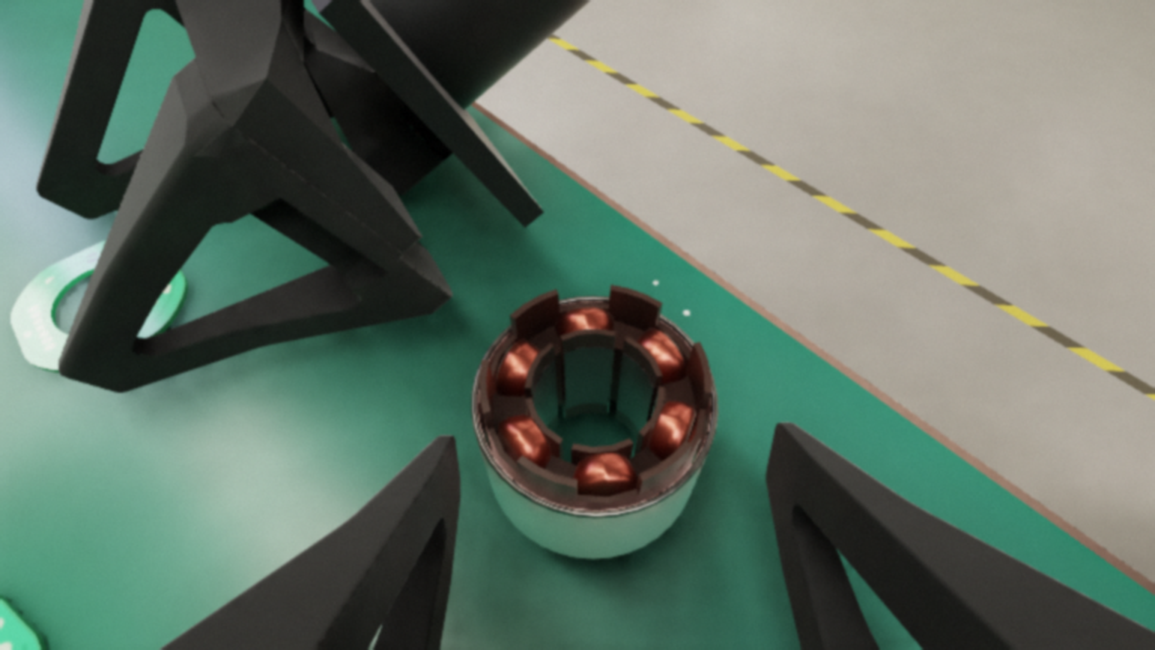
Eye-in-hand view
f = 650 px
[INFO] the copper wound silver stator at column 564, row 360_width (centimetres): 4.2
[INFO] the green ring circuit board at column 35, row 309 or the copper wound silver stator at column 564, row 360 in front: copper wound silver stator
